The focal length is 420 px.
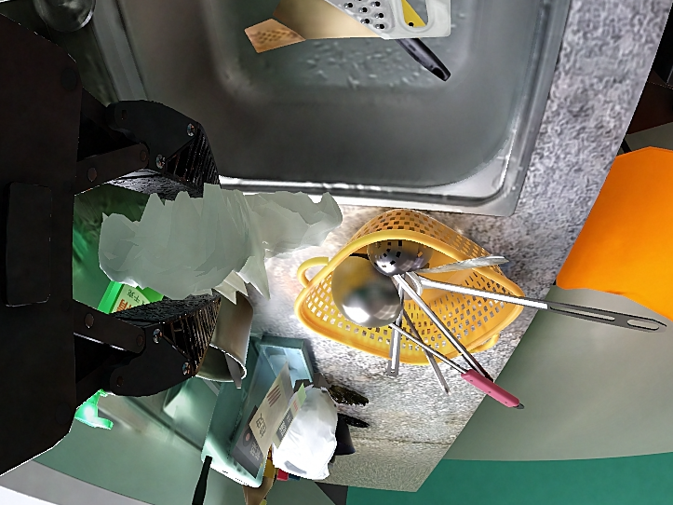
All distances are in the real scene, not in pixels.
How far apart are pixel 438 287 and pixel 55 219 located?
0.433 meters

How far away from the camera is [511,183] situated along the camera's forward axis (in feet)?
1.286

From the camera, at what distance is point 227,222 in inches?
6.21

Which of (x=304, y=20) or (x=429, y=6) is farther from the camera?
(x=304, y=20)

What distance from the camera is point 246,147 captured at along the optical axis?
18.75 inches

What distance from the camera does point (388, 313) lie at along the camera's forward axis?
466 mm

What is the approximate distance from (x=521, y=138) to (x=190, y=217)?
312mm

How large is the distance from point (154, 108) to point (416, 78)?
436mm

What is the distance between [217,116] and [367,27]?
20.6 centimetres

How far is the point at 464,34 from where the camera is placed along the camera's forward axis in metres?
0.429

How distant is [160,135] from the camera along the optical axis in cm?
12.8

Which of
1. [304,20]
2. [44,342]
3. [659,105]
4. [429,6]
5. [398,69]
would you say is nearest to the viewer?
[44,342]

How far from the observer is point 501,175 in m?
0.391

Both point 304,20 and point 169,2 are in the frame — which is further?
point 304,20

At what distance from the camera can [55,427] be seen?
0.065m

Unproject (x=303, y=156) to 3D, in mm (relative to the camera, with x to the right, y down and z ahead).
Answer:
(-37, -108, 459)

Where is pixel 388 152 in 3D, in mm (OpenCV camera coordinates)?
(57, -111, 452)
